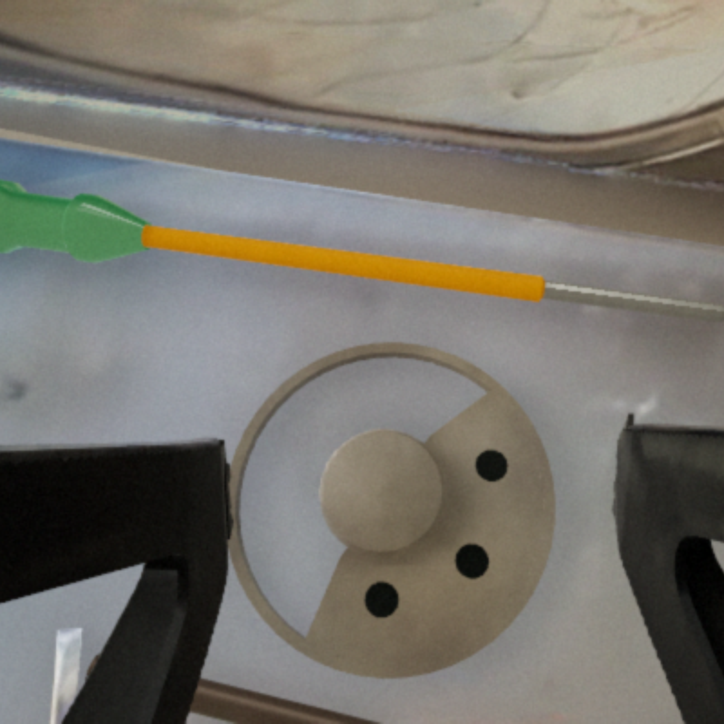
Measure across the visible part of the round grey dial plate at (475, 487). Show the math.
True size ~ 8.8 cm
Edges: (391, 342), (391, 678)
Size in pixels = 678 - 342 = 336 px
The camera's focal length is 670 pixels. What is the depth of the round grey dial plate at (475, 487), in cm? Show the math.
Distance from the camera = focal length * true size / size in pixels = 670 * 8.8 / 336 = 17.5 cm
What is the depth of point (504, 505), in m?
0.178
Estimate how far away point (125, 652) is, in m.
0.064
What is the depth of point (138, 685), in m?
0.062
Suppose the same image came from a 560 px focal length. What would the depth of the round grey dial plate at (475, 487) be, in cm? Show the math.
Distance from the camera = focal length * true size / size in pixels = 560 * 8.8 / 336 = 14.7 cm
